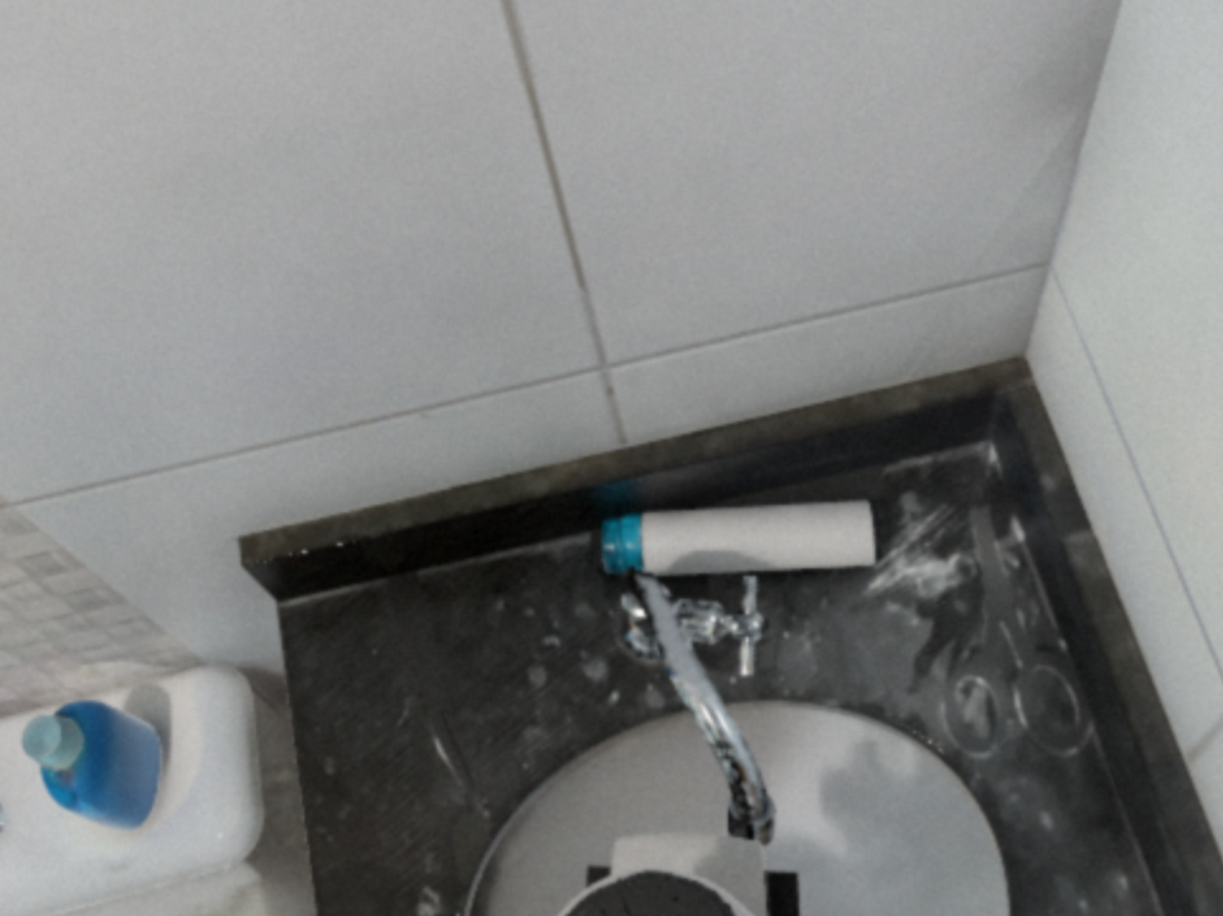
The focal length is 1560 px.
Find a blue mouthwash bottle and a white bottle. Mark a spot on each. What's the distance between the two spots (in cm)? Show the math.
Blue mouthwash bottle: at (120, 754), depth ≈ 105.9 cm
White bottle: at (696, 544), depth ≈ 97.1 cm
Difference across the image ≈ 41.3 cm
Depth difference = 105.9 - 97.1 = 8.8 cm
Total distance = √(difference across the image² + depth difference²) = √(41.3² + 8.8²) = 42.2 cm
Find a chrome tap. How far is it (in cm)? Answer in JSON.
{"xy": [696, 622], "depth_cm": 93.8}
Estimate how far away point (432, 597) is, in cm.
102.3
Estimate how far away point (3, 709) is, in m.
1.18
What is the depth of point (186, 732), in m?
1.14
